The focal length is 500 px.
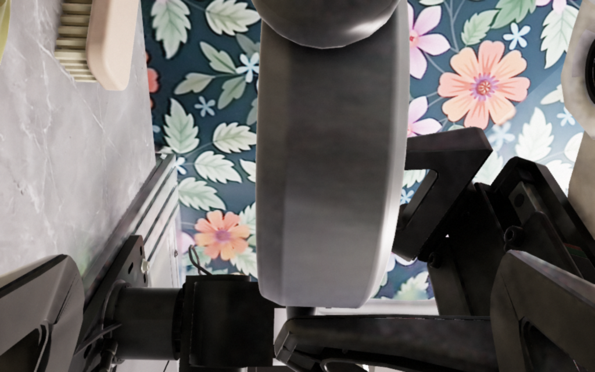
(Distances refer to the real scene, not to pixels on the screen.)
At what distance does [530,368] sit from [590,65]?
0.10 metres

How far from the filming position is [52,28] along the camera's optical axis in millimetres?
358

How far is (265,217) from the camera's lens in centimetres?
10.2

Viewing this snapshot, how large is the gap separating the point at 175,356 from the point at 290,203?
1.230 ft

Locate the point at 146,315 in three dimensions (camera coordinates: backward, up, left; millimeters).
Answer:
(-415, -109, 127)

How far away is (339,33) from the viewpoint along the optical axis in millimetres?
82

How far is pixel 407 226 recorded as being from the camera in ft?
0.73

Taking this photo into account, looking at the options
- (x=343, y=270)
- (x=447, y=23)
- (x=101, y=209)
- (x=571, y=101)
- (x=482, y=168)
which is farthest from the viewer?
(x=482, y=168)

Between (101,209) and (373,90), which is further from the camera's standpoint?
(101,209)

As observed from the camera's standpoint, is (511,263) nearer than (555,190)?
Yes

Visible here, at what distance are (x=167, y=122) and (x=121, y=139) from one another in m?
0.19

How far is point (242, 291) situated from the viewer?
40.3 cm

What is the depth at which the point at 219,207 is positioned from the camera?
0.76 meters

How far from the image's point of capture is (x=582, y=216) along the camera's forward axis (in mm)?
177

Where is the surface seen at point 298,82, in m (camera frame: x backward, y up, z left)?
(-0.094, 0.020, 0.000)

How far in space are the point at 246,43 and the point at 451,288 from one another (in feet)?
1.72

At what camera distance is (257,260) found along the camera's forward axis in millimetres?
112
